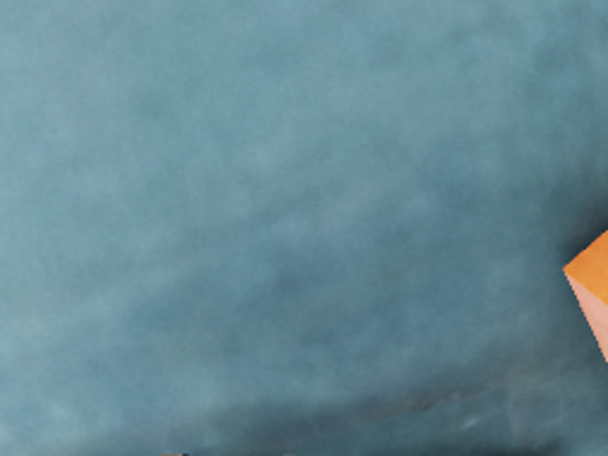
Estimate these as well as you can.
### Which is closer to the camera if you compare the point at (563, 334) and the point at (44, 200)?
The point at (44, 200)

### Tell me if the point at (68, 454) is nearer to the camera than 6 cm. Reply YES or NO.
NO

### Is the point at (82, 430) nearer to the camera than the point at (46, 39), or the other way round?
The point at (46, 39)

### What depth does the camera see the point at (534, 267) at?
14 cm

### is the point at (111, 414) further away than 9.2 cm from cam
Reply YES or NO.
YES

